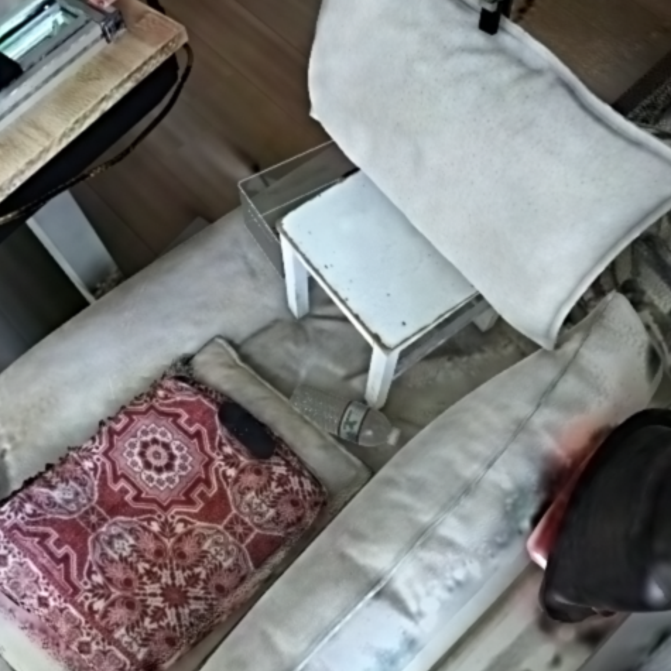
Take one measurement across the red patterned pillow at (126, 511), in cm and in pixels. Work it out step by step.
Real size ≈ 36.0 cm
Edge pixels: (68, 446), (224, 620)
Size in the image = √((224 - 68)² + (620 - 446)²) = 234 px
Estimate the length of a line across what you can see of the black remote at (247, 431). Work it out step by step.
Real size ≈ 11.4 cm
Edge pixels: (221, 405), (271, 456)
Size in the image = √((271 - 221)² + (456 - 405)²) = 71 px
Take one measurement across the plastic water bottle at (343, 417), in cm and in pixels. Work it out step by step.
Real size ≈ 17.9 cm
Edge pixels: (291, 397), (389, 434)
Size in the image = √((389 - 291)² + (434 - 397)²) = 105 px
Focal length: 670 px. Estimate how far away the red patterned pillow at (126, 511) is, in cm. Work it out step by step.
Distance = focal length × real size / size in the image = 670 × 36.0 / 234 = 103.1 cm
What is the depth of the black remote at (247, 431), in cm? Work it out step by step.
Distance = focal length × real size / size in the image = 670 × 11.4 / 71 = 107.6 cm
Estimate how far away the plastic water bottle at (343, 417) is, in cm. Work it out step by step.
Distance = focal length × real size / size in the image = 670 × 17.9 / 105 = 114.2 cm
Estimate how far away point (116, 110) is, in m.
1.059
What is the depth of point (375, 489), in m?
0.838
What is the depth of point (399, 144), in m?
0.859
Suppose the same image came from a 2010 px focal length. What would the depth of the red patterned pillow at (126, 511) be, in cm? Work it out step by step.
Distance = focal length × real size / size in the image = 2010 × 36.0 / 234 = 309.2 cm
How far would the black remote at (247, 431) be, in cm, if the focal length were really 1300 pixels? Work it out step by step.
Distance = focal length × real size / size in the image = 1300 × 11.4 / 71 = 208.7 cm
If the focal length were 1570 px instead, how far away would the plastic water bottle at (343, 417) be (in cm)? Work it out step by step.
Distance = focal length × real size / size in the image = 1570 × 17.9 / 105 = 267.6 cm
